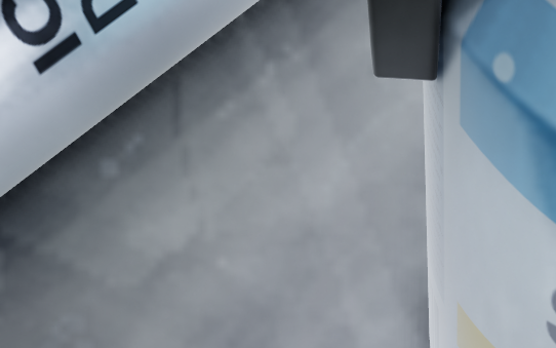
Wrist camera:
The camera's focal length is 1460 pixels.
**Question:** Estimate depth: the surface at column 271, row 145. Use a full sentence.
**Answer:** The distance from the camera to the surface at column 271, row 145 is 266 millimetres.

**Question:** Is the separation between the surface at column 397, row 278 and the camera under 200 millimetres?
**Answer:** no

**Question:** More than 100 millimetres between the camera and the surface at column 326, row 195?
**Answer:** yes

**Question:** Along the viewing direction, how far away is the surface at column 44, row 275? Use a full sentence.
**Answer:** The z-distance from the camera to the surface at column 44, row 275 is 256 millimetres.

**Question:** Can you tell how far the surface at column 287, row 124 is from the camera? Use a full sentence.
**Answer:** The surface at column 287, row 124 appears at a camera distance of 268 millimetres.

